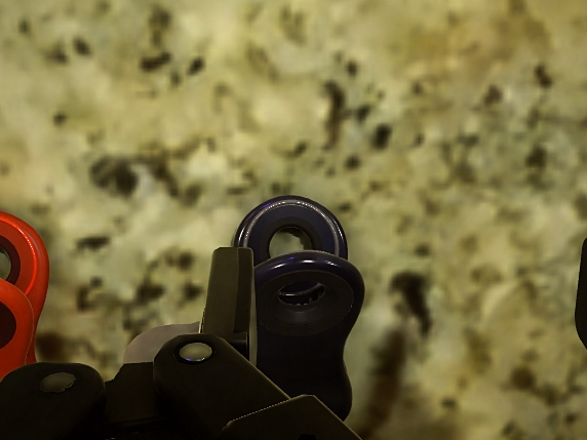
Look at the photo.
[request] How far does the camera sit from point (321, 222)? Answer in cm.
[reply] 24.3 cm
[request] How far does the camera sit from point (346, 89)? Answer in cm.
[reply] 24.1 cm
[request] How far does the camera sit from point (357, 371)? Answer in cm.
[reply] 26.4 cm
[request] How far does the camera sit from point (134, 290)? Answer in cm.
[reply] 24.9 cm
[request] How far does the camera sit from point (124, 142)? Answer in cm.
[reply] 23.8 cm
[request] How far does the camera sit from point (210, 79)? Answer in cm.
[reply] 23.6 cm
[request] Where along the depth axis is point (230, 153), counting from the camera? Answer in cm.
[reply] 24.2 cm
